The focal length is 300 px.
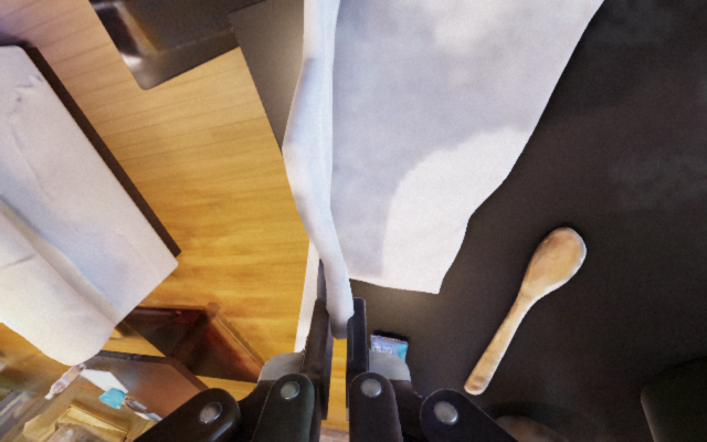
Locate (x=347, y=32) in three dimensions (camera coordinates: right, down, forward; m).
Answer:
(-0.004, -0.124, 0.196)

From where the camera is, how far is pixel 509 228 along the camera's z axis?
270 millimetres

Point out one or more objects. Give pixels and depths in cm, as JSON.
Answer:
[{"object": "wooden spoon", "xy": [539, 282], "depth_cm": 28.5}]

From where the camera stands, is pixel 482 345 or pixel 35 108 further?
pixel 35 108

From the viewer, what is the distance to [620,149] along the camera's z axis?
214mm

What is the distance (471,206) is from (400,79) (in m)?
0.117

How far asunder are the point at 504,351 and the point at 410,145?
0.289 meters

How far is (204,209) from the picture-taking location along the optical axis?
1.410 metres

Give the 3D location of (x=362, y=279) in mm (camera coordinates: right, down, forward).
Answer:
(10, 65, 331)

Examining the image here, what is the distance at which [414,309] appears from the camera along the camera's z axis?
362 millimetres

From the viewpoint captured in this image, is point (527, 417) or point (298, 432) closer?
point (298, 432)

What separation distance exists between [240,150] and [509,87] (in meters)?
1.143

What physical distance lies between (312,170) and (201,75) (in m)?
1.178

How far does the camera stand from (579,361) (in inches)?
13.86

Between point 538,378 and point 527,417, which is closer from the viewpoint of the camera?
point 538,378

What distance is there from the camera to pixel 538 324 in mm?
331

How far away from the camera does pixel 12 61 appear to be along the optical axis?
103.0 centimetres

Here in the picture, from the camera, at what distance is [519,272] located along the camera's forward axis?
296 mm
